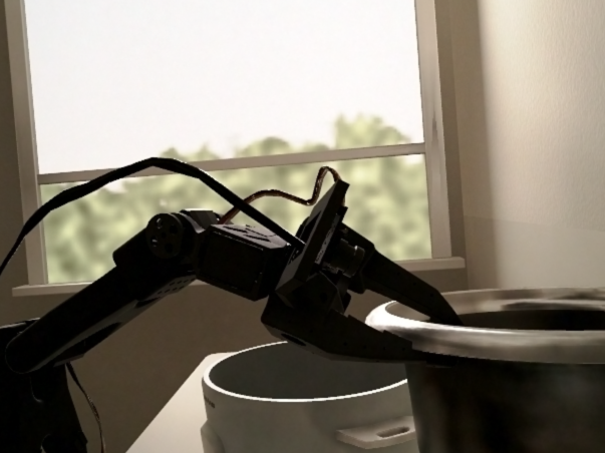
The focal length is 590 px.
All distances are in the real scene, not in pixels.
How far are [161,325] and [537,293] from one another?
4.486ft

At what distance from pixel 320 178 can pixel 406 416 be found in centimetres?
25.3

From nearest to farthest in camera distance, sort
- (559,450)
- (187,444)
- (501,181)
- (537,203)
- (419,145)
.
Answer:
(559,450), (187,444), (537,203), (501,181), (419,145)

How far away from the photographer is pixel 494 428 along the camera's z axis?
0.974ft

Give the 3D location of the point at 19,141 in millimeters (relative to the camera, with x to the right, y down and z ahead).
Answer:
(-804, -241, 1649)

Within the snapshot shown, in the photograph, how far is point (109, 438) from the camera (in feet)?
5.566

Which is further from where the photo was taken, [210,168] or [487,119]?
[210,168]

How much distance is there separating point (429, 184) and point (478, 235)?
0.674 feet

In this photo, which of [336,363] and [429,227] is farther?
[429,227]

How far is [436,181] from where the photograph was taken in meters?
1.589

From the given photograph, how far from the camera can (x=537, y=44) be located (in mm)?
958

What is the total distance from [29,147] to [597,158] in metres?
1.456

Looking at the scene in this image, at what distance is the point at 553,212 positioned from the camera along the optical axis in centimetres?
94.5

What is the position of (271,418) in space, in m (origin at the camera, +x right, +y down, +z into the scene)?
(-0.025, 0.155, 0.476)

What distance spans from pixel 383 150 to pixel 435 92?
205 mm

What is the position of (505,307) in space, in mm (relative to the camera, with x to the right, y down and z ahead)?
(155, 62, 455)

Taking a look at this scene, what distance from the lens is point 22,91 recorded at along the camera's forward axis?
64.67 inches

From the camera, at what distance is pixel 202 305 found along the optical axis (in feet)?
5.460

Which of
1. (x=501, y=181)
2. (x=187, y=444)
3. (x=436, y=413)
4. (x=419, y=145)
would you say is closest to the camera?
(x=436, y=413)

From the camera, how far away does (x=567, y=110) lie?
0.858 meters

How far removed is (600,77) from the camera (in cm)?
74.7

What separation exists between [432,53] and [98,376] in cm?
129.9

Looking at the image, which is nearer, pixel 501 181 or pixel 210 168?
pixel 501 181
